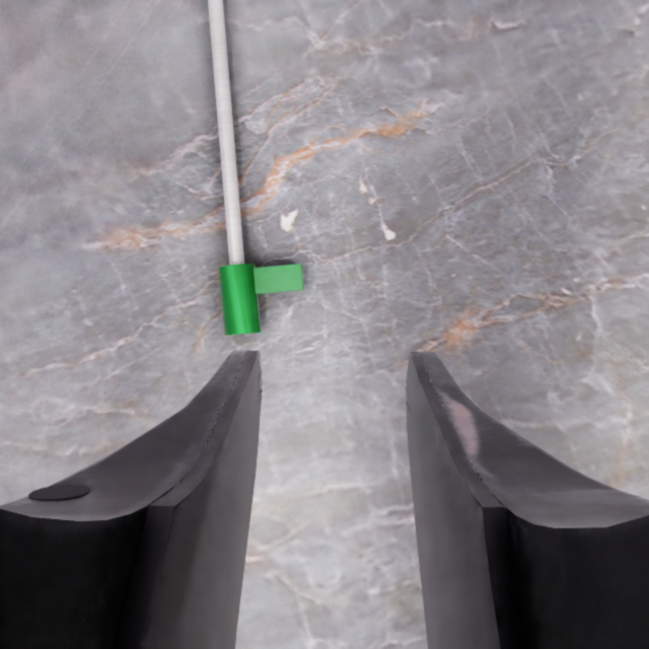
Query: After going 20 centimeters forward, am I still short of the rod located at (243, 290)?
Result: No
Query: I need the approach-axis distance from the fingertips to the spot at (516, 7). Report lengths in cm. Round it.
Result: 22 centimeters
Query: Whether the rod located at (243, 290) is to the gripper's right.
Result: No
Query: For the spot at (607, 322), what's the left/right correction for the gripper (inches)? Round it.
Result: Right 5 inches
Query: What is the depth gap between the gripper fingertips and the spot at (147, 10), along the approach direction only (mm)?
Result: 234 millimeters
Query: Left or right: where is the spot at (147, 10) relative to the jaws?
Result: Left
